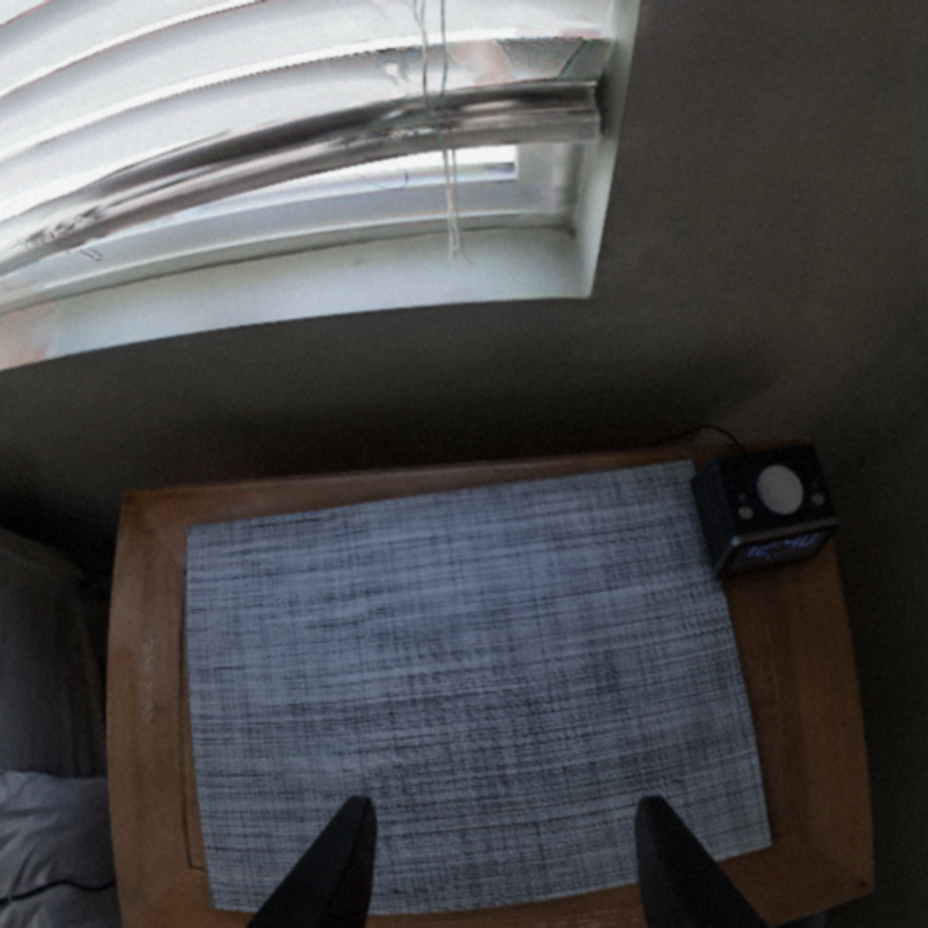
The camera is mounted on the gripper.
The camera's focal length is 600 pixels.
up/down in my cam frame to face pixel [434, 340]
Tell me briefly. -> Up in the wrist-cam view.
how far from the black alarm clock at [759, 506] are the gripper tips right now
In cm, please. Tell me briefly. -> The black alarm clock at [759, 506] is 36.4 cm away.
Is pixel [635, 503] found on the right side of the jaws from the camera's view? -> Yes.
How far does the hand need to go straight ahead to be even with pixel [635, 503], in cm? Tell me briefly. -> Roughly 36.0 cm.
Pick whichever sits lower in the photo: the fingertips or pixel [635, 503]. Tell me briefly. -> In the photo, the fingertips appear lower than pixel [635, 503].
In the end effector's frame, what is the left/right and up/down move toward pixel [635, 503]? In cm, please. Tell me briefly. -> It's 10.8 cm right and 10.9 cm down.
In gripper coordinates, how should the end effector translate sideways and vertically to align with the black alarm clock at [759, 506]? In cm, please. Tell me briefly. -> The gripper should go 18.9 cm right and 8.3 cm down.
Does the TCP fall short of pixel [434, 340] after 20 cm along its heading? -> Yes.
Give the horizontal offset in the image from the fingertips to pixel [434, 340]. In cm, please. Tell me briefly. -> For pixel [434, 340]: 5.5 cm left.
